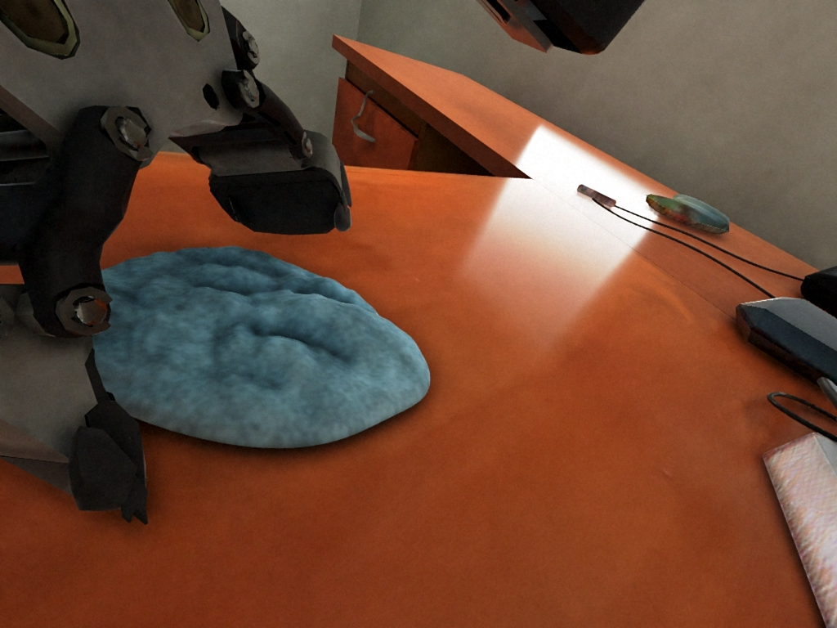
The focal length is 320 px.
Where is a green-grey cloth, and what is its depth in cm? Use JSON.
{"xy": [709, 218], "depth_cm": 53.0}
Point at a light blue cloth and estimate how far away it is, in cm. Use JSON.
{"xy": [285, 348], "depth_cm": 11.0}
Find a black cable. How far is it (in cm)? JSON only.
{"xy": [811, 425], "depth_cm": 17.4}
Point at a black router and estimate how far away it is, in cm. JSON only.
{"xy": [799, 340], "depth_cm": 26.4}
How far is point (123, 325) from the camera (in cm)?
10.7
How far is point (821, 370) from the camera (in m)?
0.25
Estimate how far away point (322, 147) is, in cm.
13.4
